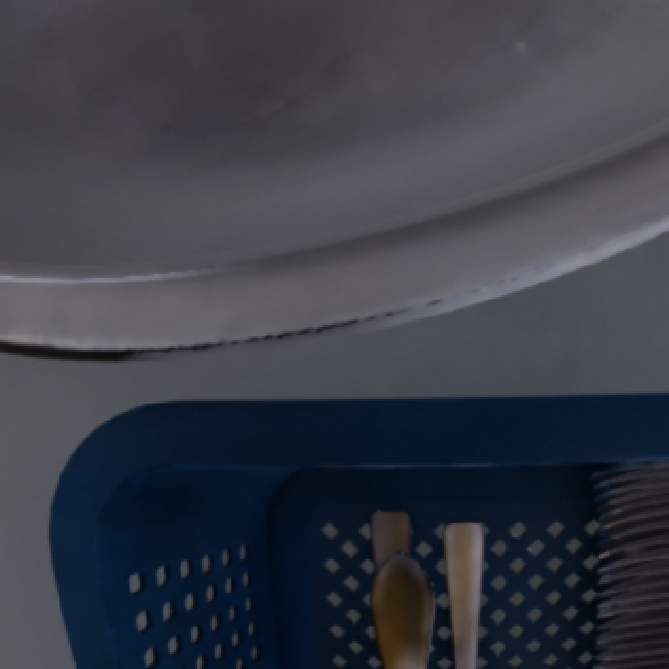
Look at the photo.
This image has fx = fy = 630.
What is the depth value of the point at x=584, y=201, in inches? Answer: 4.6in or so.
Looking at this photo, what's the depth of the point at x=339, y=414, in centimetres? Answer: I'd estimate 14.6cm.
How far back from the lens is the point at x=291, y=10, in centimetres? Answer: Depth: 26.1cm.
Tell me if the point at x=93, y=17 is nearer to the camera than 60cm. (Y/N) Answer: Y
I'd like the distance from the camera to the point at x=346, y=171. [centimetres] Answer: About 19.7cm.
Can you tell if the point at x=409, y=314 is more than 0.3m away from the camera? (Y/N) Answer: N
